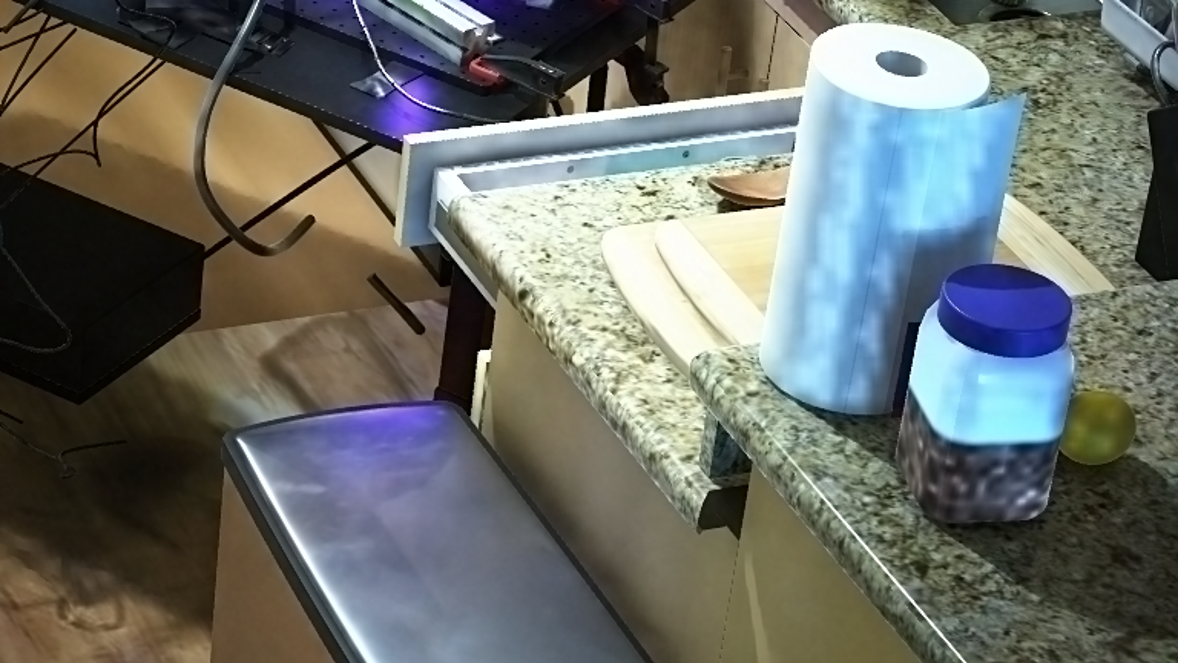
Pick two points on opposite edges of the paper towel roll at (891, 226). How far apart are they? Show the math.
Real span ≈ 30.9 cm
Endpoints: (859, 414), (925, 31)
Span in the image = √((925 − 859)² + (414 − 31)²) = 389 px
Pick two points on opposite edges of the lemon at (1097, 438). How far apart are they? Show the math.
Real span ≈ 5.9 cm
Endpoints: (1092, 464), (1108, 391)
Span in the image = √((1108 − 1092)² + (464 − 391)²) = 75 px
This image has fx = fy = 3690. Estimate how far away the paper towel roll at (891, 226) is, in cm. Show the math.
Depth = focal length × real span / span in the image = 3690 × 30.9 / 389 = 293.1 cm
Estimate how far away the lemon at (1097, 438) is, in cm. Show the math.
Depth = focal length × real span / span in the image = 3690 × 5.9 / 75 = 290.3 cm
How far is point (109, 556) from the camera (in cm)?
433.1
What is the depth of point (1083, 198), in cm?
355.3
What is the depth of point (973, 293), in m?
2.786
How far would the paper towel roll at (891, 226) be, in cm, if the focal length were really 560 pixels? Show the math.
Depth = focal length × real span / span in the image = 560 × 30.9 / 389 = 44.5 cm
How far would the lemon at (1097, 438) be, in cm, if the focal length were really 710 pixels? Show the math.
Depth = focal length × real span / span in the image = 710 × 5.9 / 75 = 55.9 cm
